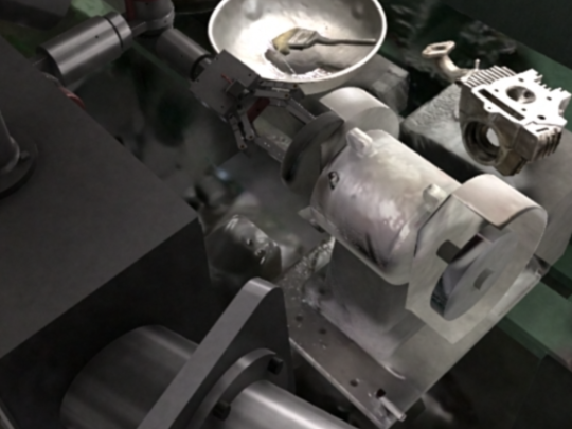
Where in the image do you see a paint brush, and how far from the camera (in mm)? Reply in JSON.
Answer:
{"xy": [308, 40], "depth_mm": 1472}

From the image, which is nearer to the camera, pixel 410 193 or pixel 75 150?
pixel 75 150

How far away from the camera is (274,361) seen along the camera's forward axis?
515mm

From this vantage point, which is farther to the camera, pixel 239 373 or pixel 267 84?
pixel 267 84

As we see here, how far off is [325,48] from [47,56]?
57.6 centimetres

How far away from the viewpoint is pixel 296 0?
5.053 ft

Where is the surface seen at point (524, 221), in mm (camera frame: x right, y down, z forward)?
(290, 8, 1012)

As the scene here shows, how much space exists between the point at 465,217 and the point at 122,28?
57.4 centimetres

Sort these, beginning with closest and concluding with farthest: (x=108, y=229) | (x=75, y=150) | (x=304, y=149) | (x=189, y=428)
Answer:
(x=189, y=428), (x=108, y=229), (x=75, y=150), (x=304, y=149)

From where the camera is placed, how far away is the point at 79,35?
1141 millimetres

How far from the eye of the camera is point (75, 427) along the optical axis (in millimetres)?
522

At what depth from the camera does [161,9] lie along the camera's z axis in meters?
1.20

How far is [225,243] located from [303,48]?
2.629 ft

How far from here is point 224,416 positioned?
18.29 inches

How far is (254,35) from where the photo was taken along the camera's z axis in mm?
1520

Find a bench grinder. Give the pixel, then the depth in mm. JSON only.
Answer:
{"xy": [376, 274], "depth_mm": 1043}

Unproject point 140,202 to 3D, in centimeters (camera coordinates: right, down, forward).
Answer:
(-9.4, -0.7, 51.1)

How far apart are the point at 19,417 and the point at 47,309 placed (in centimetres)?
8.1

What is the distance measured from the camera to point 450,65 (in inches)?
49.69
